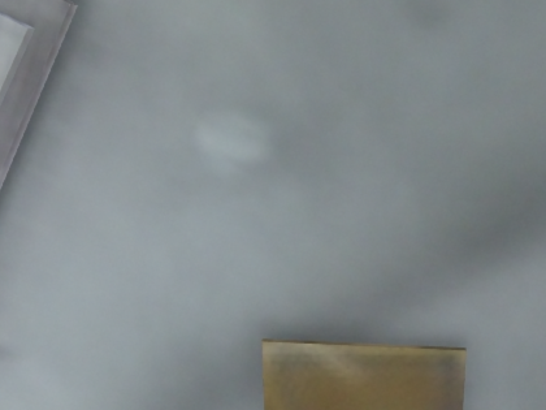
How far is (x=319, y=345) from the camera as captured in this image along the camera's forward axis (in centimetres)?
12.1

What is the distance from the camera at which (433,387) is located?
12.0cm

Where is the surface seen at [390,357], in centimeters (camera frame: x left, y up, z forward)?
(-2.3, -2.9, 12.0)

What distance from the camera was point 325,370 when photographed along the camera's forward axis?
12.2 centimetres

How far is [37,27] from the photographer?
112 millimetres

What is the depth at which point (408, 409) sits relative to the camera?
122 millimetres

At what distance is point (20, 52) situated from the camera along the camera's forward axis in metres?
0.111

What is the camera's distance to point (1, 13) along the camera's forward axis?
0.362 feet

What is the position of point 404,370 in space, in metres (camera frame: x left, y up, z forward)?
(-0.026, -0.032, 0.120)

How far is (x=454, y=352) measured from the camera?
0.118 meters

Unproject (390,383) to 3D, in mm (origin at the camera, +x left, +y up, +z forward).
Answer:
(-23, -35, 121)

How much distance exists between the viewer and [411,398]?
0.121m
